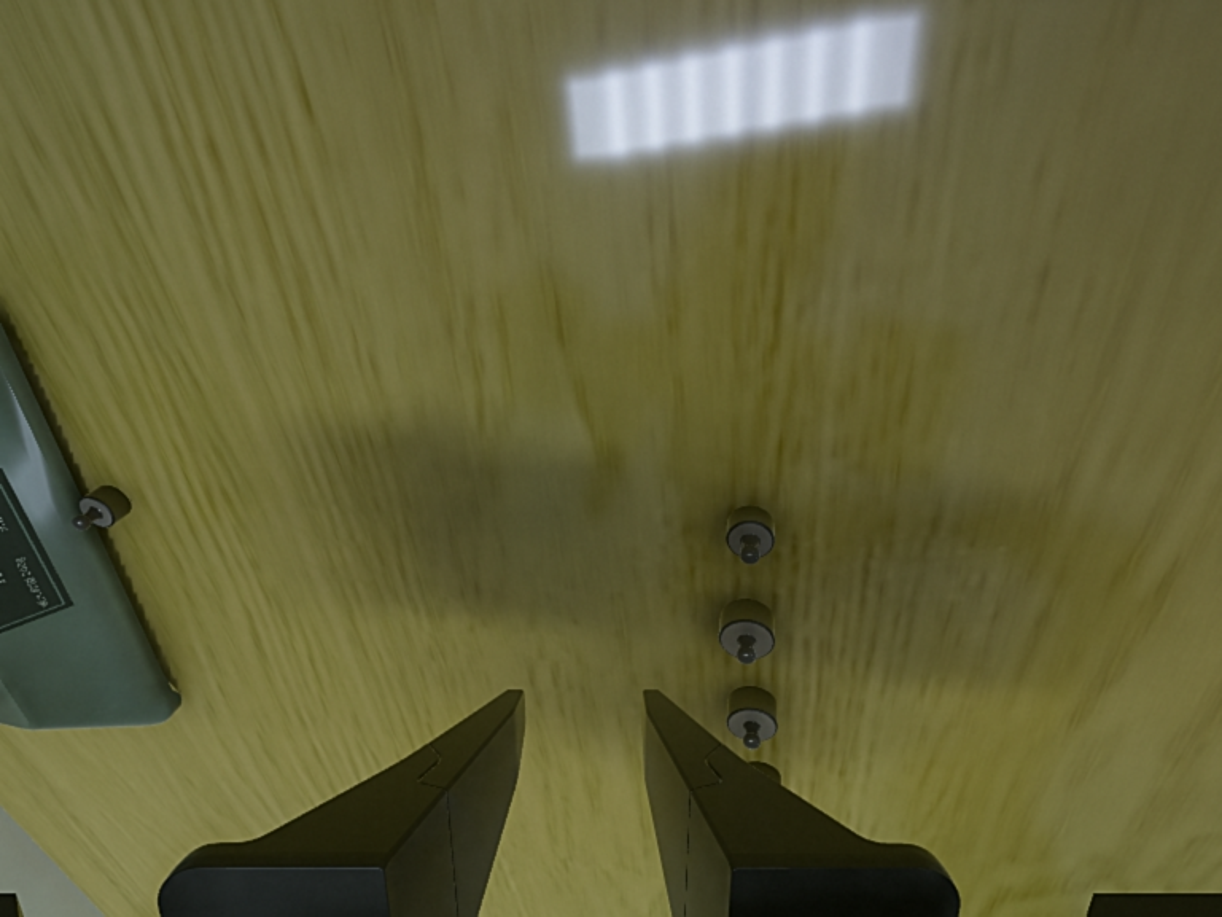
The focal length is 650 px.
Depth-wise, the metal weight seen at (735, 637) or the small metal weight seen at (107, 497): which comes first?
metal weight
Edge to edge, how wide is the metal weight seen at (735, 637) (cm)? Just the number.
1.4
